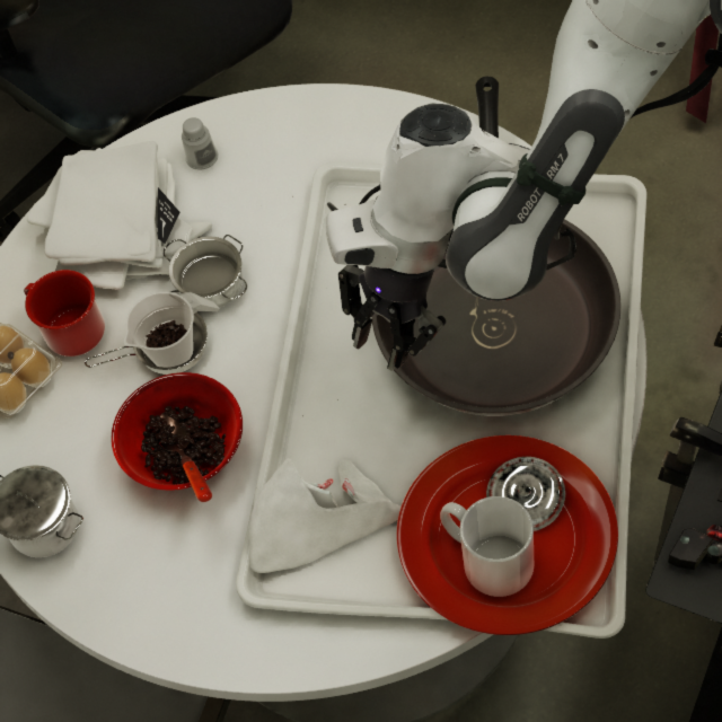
the small grey container at column 200, row 153 distance to camera	2.18 meters
distance camera to the red mug at column 63, row 307	2.10 meters
estimated depth of the metal container at column 191, row 269	2.10 meters
est. distance the red plate at column 587, row 535 to the metal container at column 191, row 269	0.65 meters
